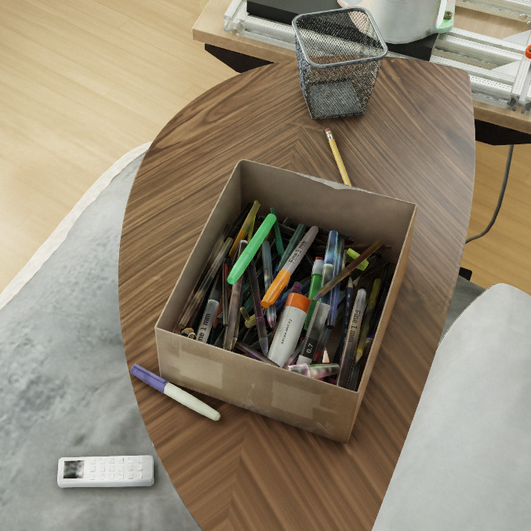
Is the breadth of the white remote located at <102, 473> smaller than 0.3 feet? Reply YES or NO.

YES

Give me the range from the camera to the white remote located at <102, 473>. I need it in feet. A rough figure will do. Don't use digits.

Five feet

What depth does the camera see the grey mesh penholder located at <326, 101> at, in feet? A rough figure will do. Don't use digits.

Four feet

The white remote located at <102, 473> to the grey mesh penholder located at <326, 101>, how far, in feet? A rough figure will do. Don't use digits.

Two feet

